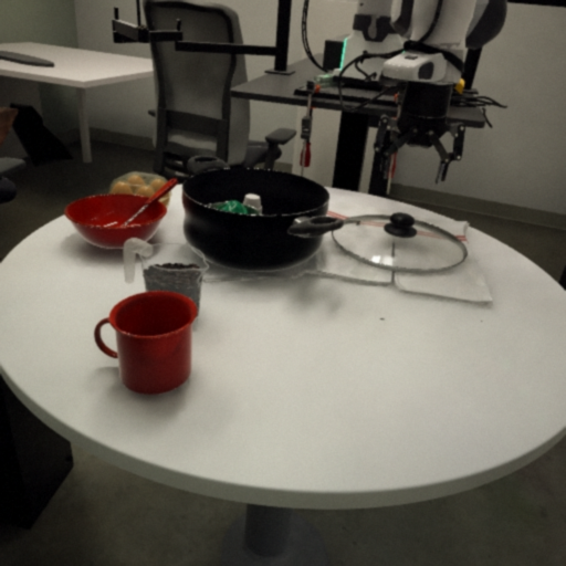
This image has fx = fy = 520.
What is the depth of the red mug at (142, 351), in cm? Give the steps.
Physical size ≈ 11.2 cm
Edges: (138, 393), (148, 291)
Apparent size = sqrt((148 - 138)^2 + (393 - 291)^2) = 102 px
Depth = focal length * physical size / apparent size = 520 * 11.2 / 102 = 57.1 cm
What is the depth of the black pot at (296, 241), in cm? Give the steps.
Physical size ≈ 22.7 cm
Edges: (182, 204), (323, 234)
Apparent size = sqrt((323 - 182)^2 + (234 - 204)^2) = 144 px
Depth = focal length * physical size / apparent size = 520 * 22.7 / 144 = 82.0 cm
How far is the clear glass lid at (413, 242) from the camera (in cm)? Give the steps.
Physical size ≈ 24.0 cm
Edges: (335, 242), (461, 242)
Apparent size = 461 - 335 = 126 px
Depth = focal length * physical size / apparent size = 520 * 24.0 / 126 = 99.0 cm
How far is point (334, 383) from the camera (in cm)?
60.2
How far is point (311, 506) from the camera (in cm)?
47.6
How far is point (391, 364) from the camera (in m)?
0.64
